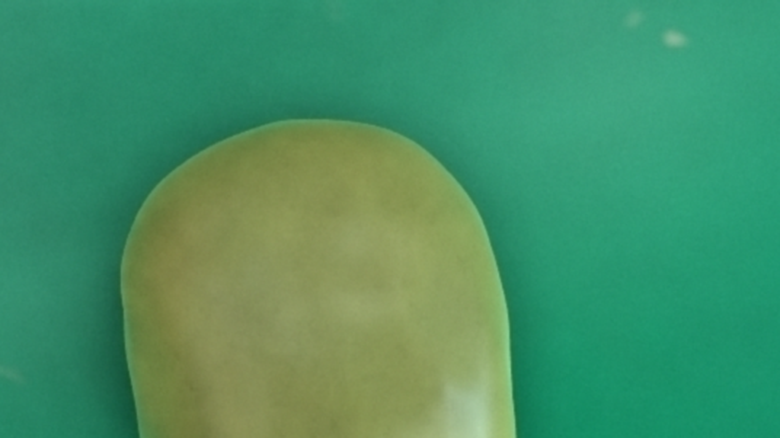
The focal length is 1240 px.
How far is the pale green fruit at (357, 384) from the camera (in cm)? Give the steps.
Physical size ≈ 4.1 cm
Edges: (135, 402), (510, 373)
Size in pixels = √((510 - 135)² + (402 - 373)²) = 376 px
Depth = focal length · physical size / size in pixels = 1240 · 4.1 / 376 = 13.5 cm
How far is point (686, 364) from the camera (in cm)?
17.0
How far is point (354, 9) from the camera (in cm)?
17.1
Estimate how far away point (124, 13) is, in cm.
17.0
